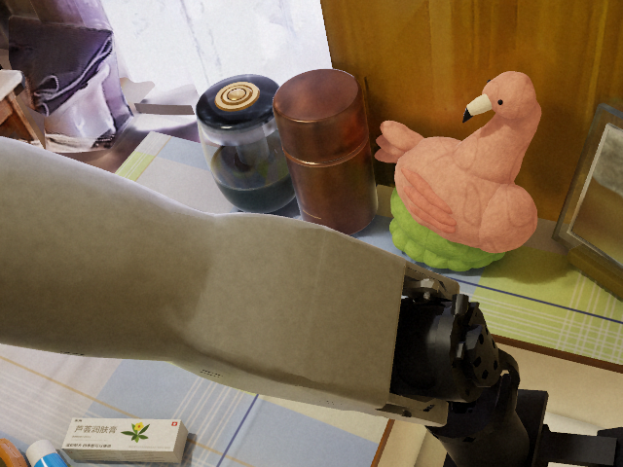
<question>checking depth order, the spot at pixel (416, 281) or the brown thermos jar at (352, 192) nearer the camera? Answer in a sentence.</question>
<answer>The spot at pixel (416, 281) is closest.</answer>
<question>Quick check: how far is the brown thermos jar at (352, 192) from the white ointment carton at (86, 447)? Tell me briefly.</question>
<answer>417 millimeters or so.</answer>
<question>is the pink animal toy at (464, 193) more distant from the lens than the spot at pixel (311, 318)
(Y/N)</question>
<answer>Y</answer>
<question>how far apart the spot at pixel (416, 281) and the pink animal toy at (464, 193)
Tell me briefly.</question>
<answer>Approximately 355 millimeters.</answer>
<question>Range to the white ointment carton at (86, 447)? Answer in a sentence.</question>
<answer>It's roughly 746 millimeters from the lens.</answer>
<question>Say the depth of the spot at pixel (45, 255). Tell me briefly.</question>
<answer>Depth: 334 millimeters.</answer>
